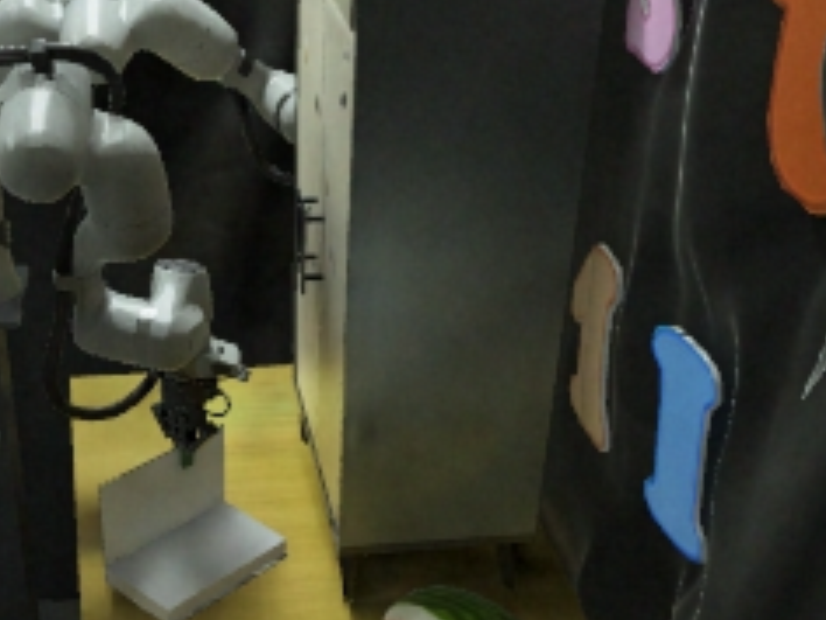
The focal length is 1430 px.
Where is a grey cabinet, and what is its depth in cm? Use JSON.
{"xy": [421, 302], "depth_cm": 200.4}
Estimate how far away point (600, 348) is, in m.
2.00
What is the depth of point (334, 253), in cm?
208.7
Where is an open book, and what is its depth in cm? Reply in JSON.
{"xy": [169, 520], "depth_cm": 236.1}
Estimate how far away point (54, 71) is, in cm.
177.0
